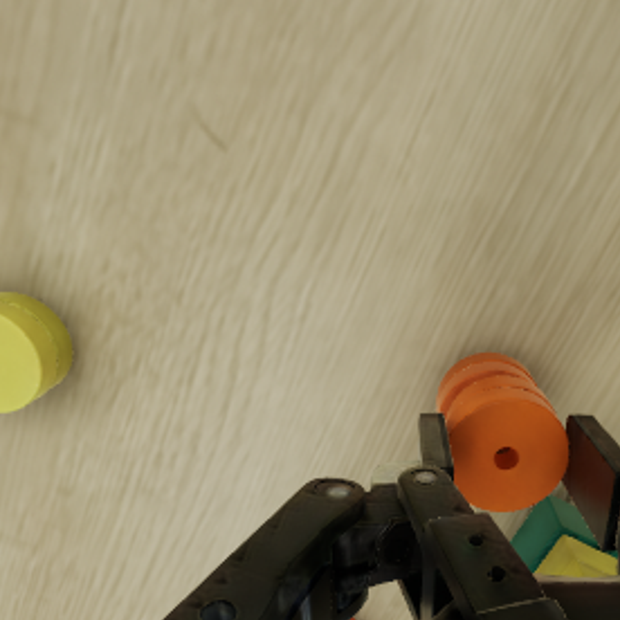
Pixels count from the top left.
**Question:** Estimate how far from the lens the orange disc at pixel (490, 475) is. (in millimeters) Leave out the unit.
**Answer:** 154

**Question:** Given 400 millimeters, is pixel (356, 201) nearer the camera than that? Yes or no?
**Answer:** Yes.

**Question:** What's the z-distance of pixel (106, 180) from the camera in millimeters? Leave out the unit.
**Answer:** 207

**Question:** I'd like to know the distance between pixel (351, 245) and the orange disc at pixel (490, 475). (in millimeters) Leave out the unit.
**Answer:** 88

